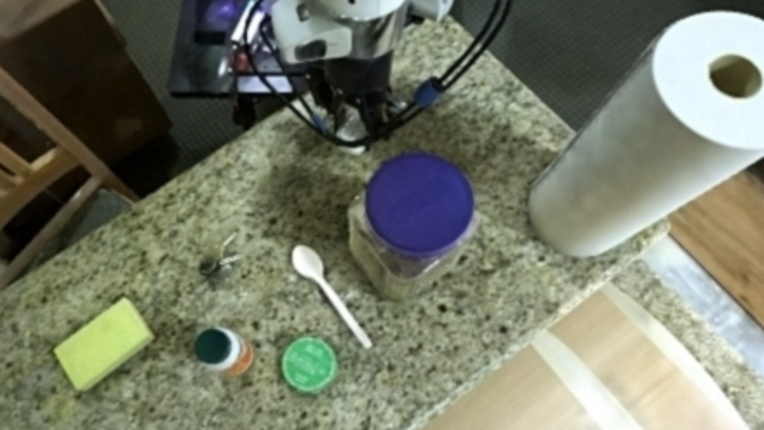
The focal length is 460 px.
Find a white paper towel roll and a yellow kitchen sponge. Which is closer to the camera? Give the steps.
White paper towel roll: at (752, 89), depth ≈ 38.0 cm
Yellow kitchen sponge: at (86, 369), depth ≈ 60.1 cm
Comparison: 38.0 < 60.1
Answer: white paper towel roll
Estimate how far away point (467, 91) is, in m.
0.713
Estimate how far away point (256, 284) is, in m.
0.643
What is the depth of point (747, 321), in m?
0.891
